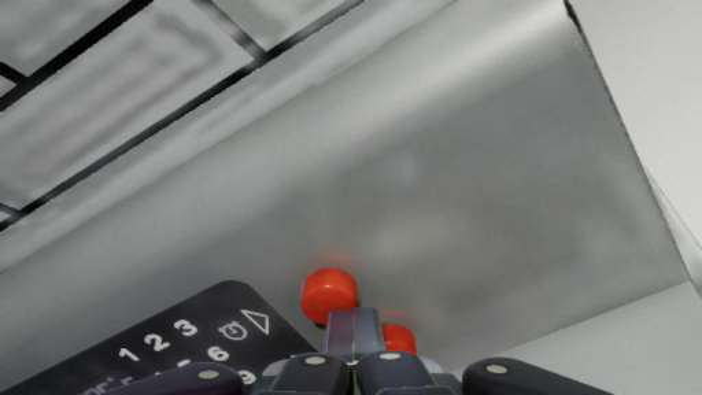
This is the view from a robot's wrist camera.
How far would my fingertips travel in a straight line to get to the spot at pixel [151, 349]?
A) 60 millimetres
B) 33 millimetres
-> A
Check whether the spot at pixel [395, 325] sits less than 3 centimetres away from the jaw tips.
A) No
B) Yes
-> B
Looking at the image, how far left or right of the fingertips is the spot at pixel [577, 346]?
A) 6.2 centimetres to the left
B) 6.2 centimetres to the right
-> B
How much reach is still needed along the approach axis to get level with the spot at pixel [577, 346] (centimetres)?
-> 0.9 centimetres
